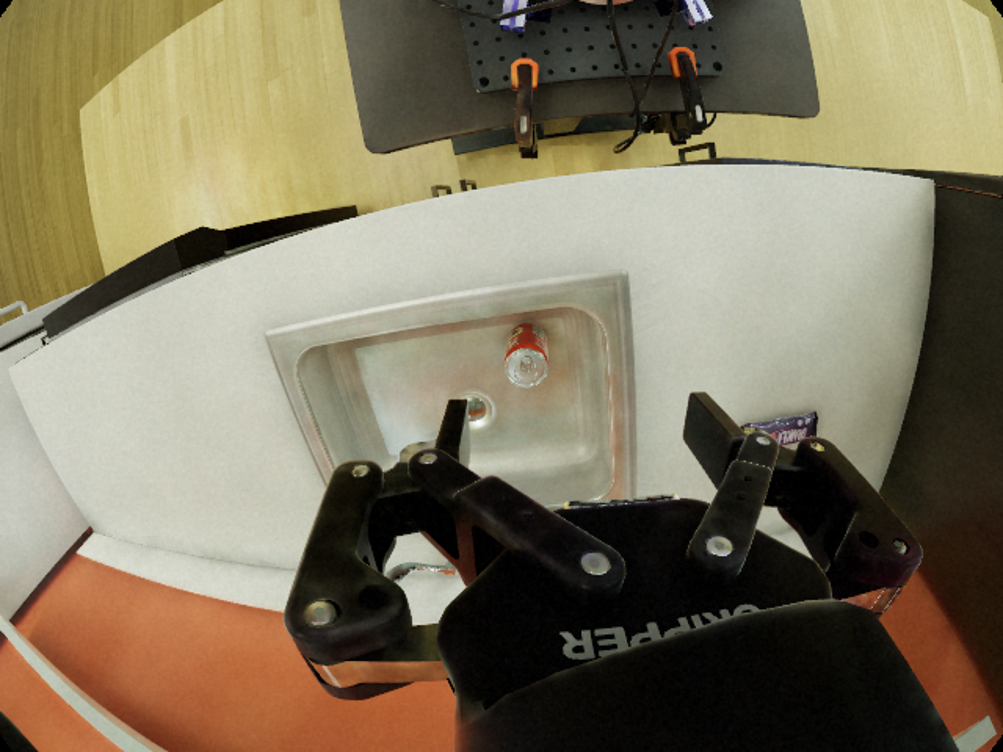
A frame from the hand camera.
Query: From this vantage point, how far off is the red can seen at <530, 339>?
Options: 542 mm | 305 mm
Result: 542 mm
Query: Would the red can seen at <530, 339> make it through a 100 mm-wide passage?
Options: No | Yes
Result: Yes
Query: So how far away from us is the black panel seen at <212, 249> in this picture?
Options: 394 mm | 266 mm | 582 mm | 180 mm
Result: 582 mm
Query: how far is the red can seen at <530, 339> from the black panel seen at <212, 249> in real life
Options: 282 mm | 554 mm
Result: 554 mm
